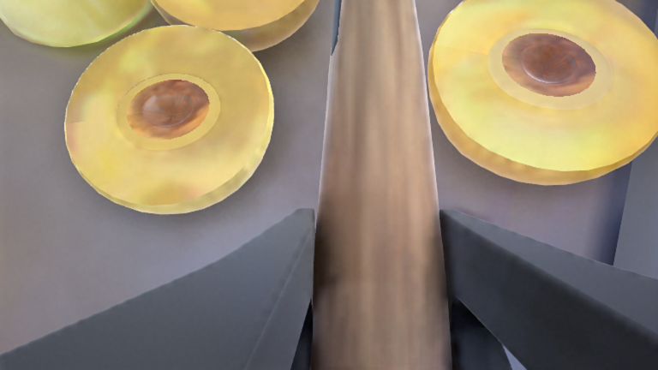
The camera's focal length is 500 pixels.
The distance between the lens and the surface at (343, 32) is 3.4 inches.
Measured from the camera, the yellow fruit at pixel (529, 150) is 5.6 inches away.
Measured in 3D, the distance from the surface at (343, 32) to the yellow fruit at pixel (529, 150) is 3.1 inches.
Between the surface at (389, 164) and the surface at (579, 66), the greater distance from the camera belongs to the surface at (579, 66).
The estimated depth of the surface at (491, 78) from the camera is 5.9 inches.
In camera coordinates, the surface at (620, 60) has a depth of 6.0 inches.
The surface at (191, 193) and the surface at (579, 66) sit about 4.8 inches from each other.
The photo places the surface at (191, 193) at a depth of 5.6 inches.
